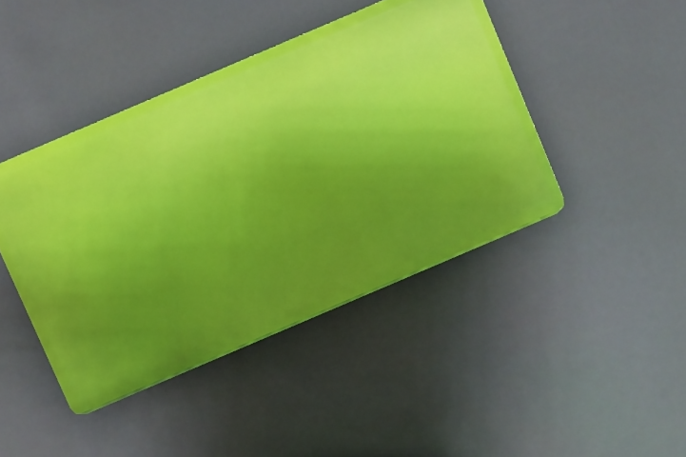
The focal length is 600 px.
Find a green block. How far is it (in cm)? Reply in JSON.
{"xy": [313, 207], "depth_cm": 6.8}
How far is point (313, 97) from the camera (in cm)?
6.7
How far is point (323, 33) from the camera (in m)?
0.07
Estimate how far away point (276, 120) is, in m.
0.07
